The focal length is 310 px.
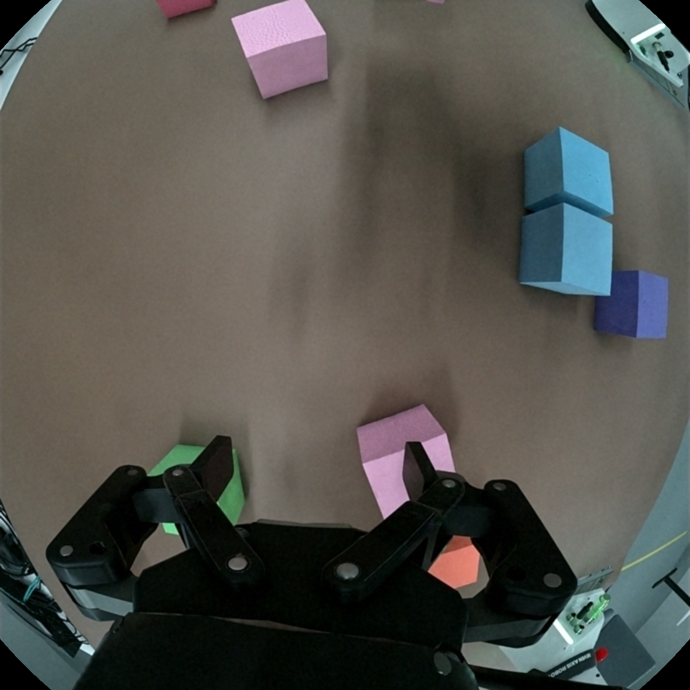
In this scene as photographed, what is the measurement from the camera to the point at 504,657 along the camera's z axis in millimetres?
361

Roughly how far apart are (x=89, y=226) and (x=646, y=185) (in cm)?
63.6

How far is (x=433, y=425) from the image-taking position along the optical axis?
0.213 m

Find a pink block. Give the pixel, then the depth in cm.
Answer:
(275, 62), 16.3 cm

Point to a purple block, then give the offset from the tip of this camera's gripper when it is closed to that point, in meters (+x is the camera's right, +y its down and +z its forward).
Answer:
[646,318], offset (0.284, -0.079, 0.028)

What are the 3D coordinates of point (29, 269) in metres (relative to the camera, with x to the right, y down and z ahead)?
(-0.361, -0.087, 0.219)

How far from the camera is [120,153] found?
208 millimetres

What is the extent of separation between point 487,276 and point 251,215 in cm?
19.9

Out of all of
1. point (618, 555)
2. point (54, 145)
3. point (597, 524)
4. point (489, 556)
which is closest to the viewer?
point (489, 556)

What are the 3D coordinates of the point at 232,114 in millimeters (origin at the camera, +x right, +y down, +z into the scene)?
(-98, -202, 209)

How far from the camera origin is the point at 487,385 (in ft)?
0.833

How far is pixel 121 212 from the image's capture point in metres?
0.218

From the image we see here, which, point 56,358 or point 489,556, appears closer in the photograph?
point 489,556

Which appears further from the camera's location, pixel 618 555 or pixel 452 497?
pixel 618 555

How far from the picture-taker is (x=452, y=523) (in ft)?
0.318

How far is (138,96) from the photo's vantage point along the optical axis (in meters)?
0.197

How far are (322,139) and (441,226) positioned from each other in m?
0.121

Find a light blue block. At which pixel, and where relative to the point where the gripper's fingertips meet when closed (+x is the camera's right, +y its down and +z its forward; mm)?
(554,249), offset (168, -126, 29)

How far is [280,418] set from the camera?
0.827 ft

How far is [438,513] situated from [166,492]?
0.311 ft
